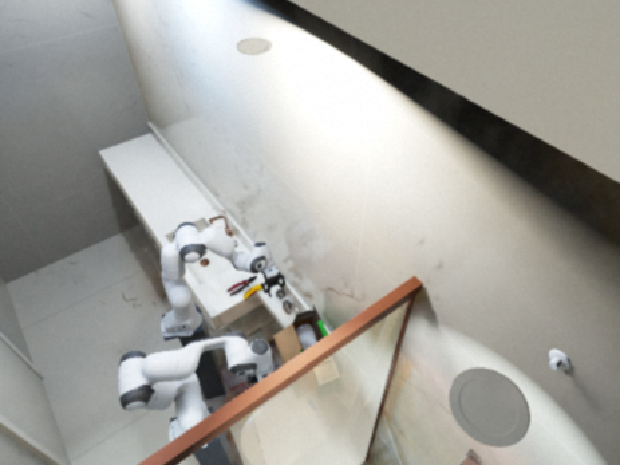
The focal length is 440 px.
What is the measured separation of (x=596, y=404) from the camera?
1.076 m

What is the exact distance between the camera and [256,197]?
7.933 ft

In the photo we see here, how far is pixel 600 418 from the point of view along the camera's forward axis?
42.80 inches

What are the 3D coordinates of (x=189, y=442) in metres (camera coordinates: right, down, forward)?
(-0.303, 0.529, 1.137)

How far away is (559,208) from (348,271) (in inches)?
41.43

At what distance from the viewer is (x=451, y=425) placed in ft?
5.721

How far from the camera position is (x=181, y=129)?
3037 mm

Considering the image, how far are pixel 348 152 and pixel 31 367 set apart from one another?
2.921m

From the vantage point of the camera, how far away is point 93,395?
321.2 cm

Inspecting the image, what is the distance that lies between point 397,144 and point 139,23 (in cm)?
222.0

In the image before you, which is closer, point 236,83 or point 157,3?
point 236,83

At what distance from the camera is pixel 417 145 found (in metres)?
1.188

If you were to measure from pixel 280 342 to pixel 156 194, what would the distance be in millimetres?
1594

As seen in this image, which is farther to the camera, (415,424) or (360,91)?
(415,424)

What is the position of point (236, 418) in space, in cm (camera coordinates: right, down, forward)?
(-19.6, 49.6, 120.1)

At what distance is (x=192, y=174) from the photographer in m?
3.282

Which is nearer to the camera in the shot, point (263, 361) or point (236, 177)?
point (263, 361)
